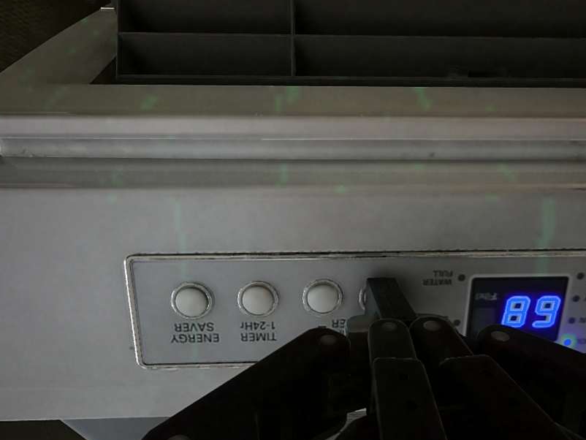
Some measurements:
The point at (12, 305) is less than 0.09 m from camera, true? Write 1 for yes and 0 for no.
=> 0
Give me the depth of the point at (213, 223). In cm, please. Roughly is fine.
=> 16 cm
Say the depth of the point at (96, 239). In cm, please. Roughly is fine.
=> 16 cm
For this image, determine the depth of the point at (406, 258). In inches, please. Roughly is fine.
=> 6 in
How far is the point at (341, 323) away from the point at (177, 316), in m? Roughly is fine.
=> 0.06 m
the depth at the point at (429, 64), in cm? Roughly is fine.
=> 22 cm
